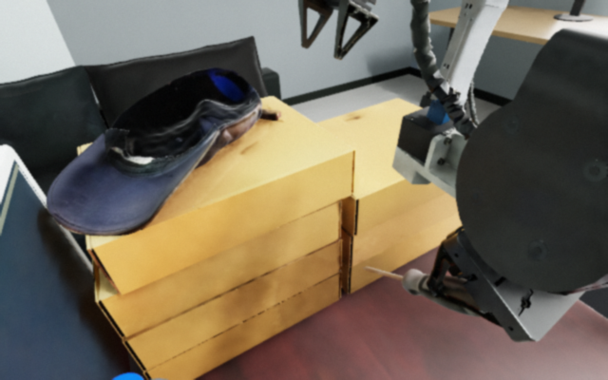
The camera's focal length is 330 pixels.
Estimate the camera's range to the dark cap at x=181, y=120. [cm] 45.1 cm
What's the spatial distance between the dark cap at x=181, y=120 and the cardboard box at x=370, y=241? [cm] 30.8 cm
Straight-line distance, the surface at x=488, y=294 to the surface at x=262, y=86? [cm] 176.8 cm
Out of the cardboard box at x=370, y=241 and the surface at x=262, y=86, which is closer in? The cardboard box at x=370, y=241
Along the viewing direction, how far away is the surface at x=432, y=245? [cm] 57.7 cm
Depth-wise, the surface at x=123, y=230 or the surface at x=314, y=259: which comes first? The surface at x=123, y=230
